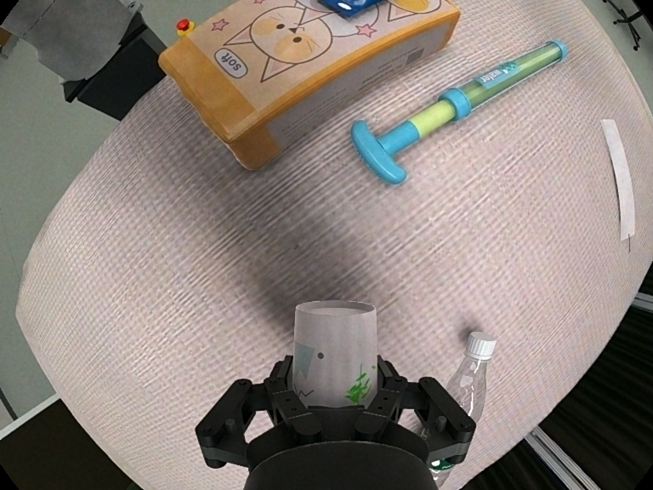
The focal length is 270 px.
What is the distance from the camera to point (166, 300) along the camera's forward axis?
264mm

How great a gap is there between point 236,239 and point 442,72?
0.29 m

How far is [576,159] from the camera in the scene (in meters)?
0.26

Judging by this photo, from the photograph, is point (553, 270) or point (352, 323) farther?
point (553, 270)

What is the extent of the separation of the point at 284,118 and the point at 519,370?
40.7cm

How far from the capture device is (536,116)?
0.824 ft

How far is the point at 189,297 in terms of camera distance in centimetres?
26.4

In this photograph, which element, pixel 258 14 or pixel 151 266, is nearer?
pixel 258 14

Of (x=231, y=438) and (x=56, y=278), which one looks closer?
(x=231, y=438)

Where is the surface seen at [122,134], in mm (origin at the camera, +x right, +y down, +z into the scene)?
(-255, -137, 251)

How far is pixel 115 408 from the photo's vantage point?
276 mm

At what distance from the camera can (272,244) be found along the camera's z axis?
0.26 meters

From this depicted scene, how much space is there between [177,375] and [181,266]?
14.0cm

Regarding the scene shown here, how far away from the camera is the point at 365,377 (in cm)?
14.8

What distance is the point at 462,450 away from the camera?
0.308 ft

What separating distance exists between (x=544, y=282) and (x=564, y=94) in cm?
28.7

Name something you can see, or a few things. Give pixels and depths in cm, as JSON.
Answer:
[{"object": "toy water gun", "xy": [485, 84], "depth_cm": 21.9}, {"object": "white paper tag", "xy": [624, 203], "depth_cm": 25.3}]

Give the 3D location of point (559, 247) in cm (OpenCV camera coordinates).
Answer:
(30.4, 0.4, 26.2)
